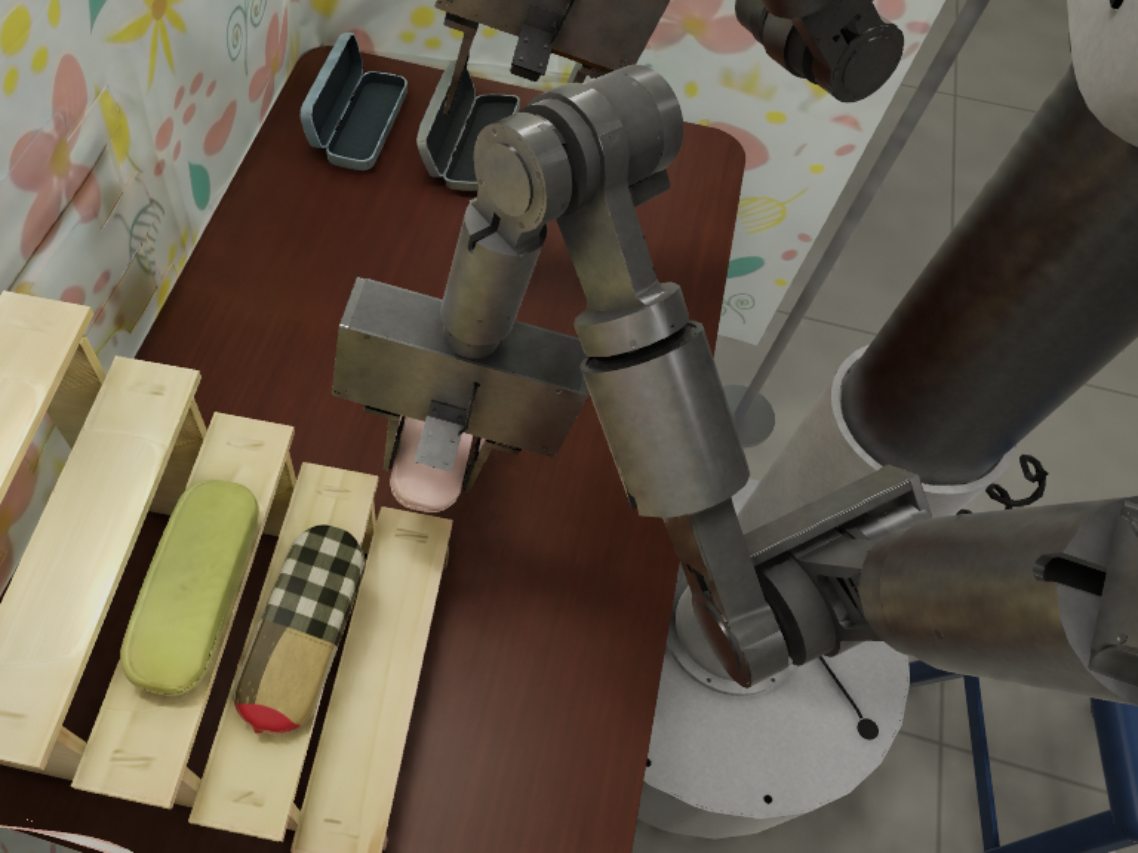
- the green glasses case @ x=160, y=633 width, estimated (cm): 6
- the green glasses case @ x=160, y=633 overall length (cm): 16
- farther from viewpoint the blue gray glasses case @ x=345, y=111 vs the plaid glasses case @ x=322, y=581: blue gray glasses case
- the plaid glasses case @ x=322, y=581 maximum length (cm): 16
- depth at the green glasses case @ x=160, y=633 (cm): 63
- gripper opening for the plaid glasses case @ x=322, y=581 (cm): 6
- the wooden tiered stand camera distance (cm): 63
